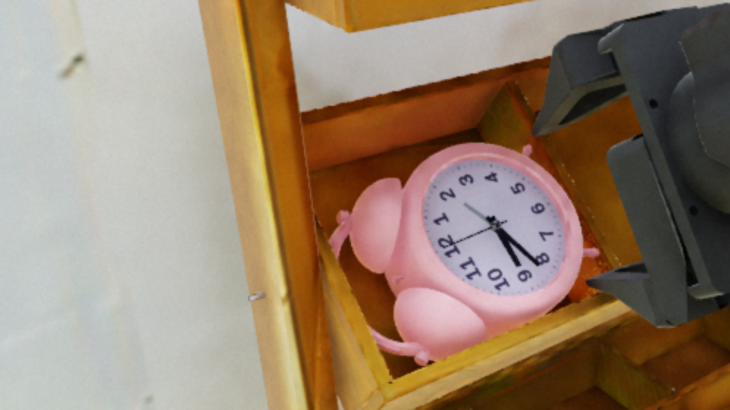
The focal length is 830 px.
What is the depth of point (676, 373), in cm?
67.9
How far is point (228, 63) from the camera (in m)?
0.306
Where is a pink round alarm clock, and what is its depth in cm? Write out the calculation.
Position in the image: (469, 254)
Endpoints: (388, 283), (568, 196)
Span in the image = √((568 − 388)² + (283 − 196)²) = 200 px
Real span ≈ 9.7 cm
Depth = focal length × real span / span in the image = 830 × 9.7 / 200 = 40.3 cm
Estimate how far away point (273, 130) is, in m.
0.306
